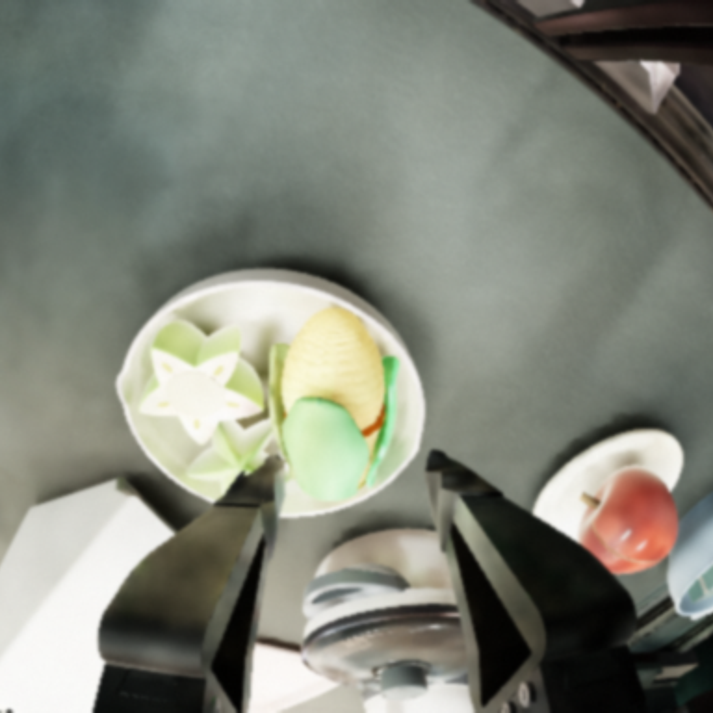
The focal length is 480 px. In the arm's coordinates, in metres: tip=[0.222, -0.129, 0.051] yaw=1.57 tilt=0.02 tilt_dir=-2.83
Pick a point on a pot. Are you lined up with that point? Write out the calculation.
Pot: pixel (355, 563)
Spot straight below the gripper: (351, 419)
Error right in the picture ≈ 0.006 m
Error up in the picture ≈ -0.125 m
Picture right, in the arm's axes = (cos(yaw), sin(yaw)) = (cos(1.57), sin(1.57)) = (0.001, 1.000)
Picture up, in the arm's axes = (-sin(yaw), cos(yaw)) = (-1.000, 0.001)
Move = error right × picture right + error up × picture up = 0.006 × (0.001, 1.000) + (-0.125) × (-1.000, 0.001) = (0.125, 0.006) m
Target = tip + move = (0.222, -0.129) + (0.125, 0.006) = (0.347, -0.123) m
Length of the move = √(0.125² + 0.006²) = 0.125 m
Lined up (within 0.02 m)? 0.125 ≥ 0.02, so no
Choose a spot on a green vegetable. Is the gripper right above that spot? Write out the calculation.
Green vegetable: pixel (312, 452)
Spot straight below the gripper: (351, 419)
Error right in the picture ≈ -0.013 m
Error up in the picture ≈ -0.014 m
Picture right, in the arm's axes = (cos(yaw), sin(yaw)) = (cos(1.57), sin(1.57)) = (0.001, 1.000)
Picture up, in the arm's axes = (-sin(yaw), cos(yaw)) = (-1.000, 0.001)
Move = error right × picture right + error up × picture up = -0.013 × (0.001, 1.000) + (-0.014) × (-1.000, 0.001) = (0.014, -0.013) m
Target = tip + move = (0.222, -0.129) + (0.014, -0.013) = (0.236, -0.142) m
Length of the move = √(0.014² + (-0.013)²) = 0.019 m
Lined up (within 0.02 m)? 0.019 < 0.02, so yes
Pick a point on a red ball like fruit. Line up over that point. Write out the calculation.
Red ball like fruit: pixel (643, 496)
Spot straight below the gripper: (351, 419)
Error right in the picture ≈ 0.149 m
Error up in the picture ≈ -0.063 m
Picture right, in the arm's axes = (cos(yaw), sin(yaw)) = (cos(1.57), sin(1.57)) = (0.001, 1.000)
Picture up, in the arm's axes = (-sin(yaw), cos(yaw)) = (-1.000, 0.001)
Move = error right × picture right + error up × picture up = 0.149 × (0.001, 1.000) + (-0.063) × (-1.000, 0.001) = (0.063, 0.149) m
Target = tip + move = (0.222, -0.129) + (0.063, 0.149) = (0.285, 0.020) m
Length of the move = √(0.063² + 0.149²) = 0.162 m
Lined up before the move (within 0.02 m)? 0.162 ≥ 0.02, so no
